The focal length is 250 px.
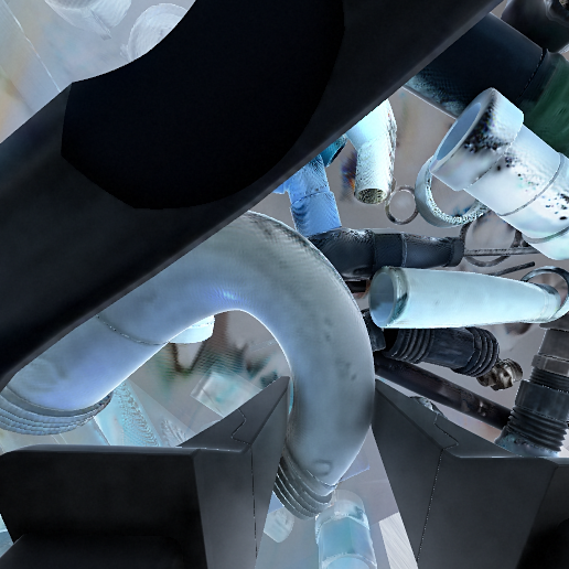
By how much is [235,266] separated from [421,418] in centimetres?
6.8

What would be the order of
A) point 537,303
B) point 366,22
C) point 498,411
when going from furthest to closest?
point 498,411 > point 537,303 > point 366,22

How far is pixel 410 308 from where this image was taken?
12.6cm

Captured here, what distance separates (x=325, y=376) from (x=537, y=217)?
15.0cm

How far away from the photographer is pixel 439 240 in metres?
0.154

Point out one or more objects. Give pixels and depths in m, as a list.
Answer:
- white pipe coupling (484, 156): 0.121 m

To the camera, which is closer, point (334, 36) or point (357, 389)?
point (334, 36)

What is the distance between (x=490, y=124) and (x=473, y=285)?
7.5cm

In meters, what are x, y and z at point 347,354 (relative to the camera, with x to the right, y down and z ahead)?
(0.022, 0.025, 0.075)

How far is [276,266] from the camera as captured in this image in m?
0.074

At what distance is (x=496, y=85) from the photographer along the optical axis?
5.23 inches

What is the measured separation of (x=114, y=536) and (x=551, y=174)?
20.1 cm

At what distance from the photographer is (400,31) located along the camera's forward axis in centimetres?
1.4

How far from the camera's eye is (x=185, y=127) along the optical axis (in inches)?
0.65

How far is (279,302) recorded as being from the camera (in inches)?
2.97

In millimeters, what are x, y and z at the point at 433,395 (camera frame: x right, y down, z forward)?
(118, 89, 164)

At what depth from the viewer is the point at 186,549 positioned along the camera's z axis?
3.2 cm

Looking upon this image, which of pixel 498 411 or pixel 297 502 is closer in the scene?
pixel 297 502
